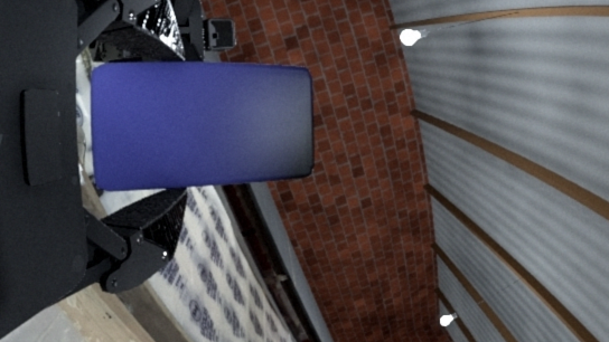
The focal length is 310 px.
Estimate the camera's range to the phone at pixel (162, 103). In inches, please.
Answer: 6.8
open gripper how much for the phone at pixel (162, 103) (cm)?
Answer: 7.7
